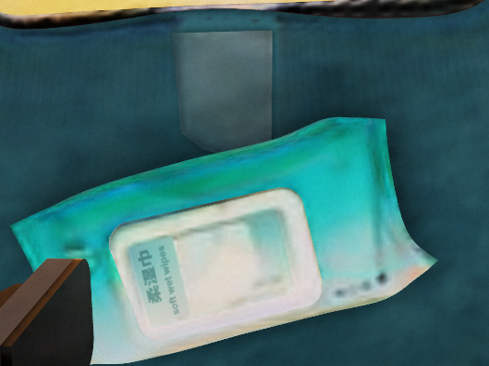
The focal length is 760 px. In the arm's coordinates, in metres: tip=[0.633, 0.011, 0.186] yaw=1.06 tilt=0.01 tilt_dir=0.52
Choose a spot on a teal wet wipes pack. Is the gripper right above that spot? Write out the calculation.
Teal wet wipes pack: at (165, 291)
Spot straight below the gripper: (313, 85)
Error right in the picture ≈ -0.076 m
Error up in the picture ≈ -0.101 m
Picture right, in the arm's axes = (cos(yaw), sin(yaw)) = (cos(1.06), sin(1.06)) = (0.489, 0.872)
Picture up, in the arm's axes = (-sin(yaw), cos(yaw)) = (-0.872, 0.489)
Move = error right × picture right + error up × picture up = -0.076 × (0.489, 0.872) + (-0.101) × (-0.872, 0.489) = (0.051, -0.116) m
New position = tip + move = (0.633, 0.011) + (0.051, -0.116) = (0.684, -0.105) m
Distance to move = √(0.051² + (-0.116)²) = 0.127 m
Lined up (within 0.02 m)? 0.127 ≥ 0.02, so no
